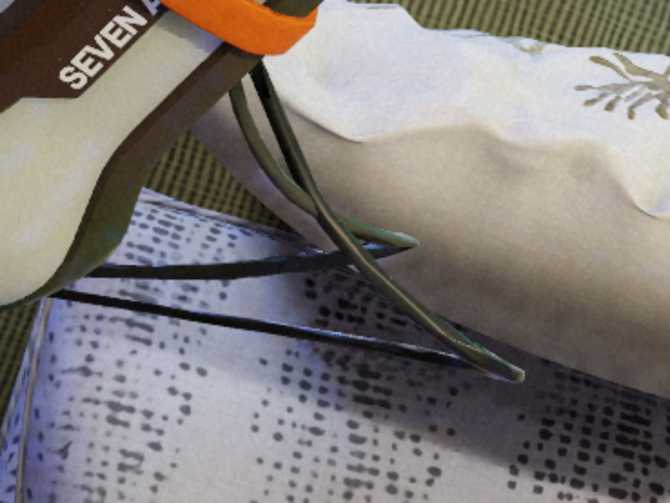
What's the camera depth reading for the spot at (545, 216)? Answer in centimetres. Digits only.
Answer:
114.9
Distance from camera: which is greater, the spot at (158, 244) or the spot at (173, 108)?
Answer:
spot at (158, 244)
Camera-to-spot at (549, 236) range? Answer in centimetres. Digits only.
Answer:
115.5
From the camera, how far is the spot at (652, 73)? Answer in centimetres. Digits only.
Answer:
117.0
